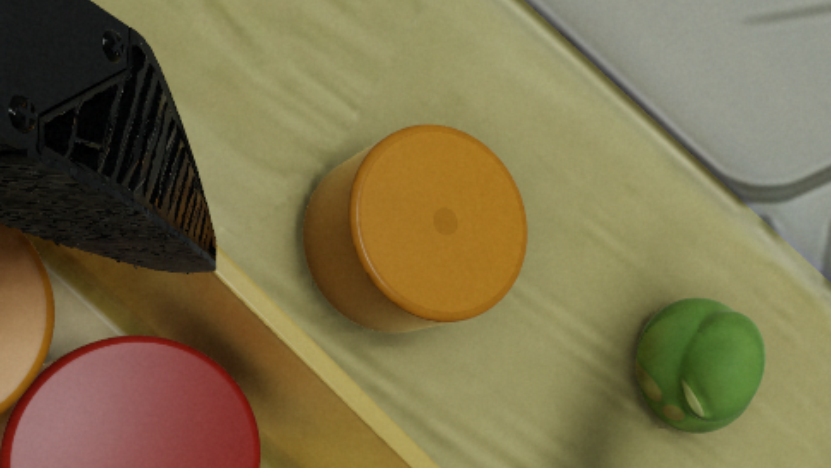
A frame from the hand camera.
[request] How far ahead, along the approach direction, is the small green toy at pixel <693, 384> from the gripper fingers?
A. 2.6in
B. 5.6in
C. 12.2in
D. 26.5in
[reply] B.
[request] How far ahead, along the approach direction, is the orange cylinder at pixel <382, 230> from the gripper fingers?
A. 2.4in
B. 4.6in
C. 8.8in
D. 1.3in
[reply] A.
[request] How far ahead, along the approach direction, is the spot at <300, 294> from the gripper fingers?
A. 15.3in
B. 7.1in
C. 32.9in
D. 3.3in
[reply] D.
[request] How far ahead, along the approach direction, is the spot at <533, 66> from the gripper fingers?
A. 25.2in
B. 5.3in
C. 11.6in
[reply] B.
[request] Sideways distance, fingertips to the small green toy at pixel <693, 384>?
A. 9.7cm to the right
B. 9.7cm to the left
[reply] A.
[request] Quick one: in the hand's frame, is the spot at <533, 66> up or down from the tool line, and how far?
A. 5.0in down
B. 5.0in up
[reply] B.
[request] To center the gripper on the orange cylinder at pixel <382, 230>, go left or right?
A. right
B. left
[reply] A.
